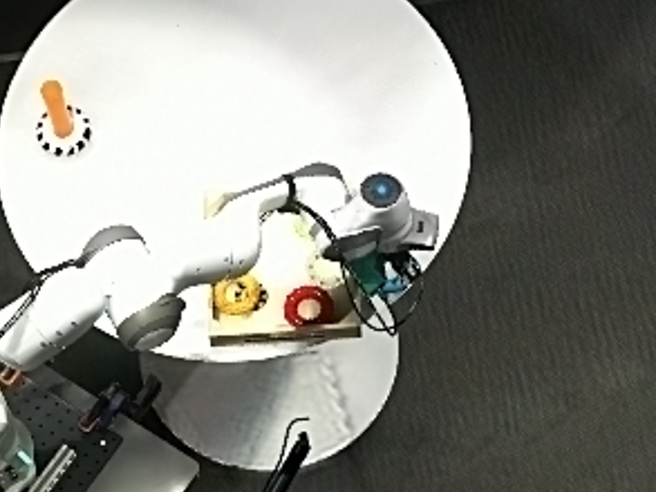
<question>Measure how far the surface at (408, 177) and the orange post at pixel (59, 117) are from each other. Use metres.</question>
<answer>roughly 0.67 metres</answer>
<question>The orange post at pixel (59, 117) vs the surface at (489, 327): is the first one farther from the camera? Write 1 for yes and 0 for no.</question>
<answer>0</answer>
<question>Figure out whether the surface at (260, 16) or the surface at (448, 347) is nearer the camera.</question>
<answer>the surface at (260, 16)</answer>
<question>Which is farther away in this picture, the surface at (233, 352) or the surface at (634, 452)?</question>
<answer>the surface at (634, 452)</answer>
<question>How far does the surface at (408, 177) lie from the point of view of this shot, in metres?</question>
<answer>roughly 4.59 metres</answer>
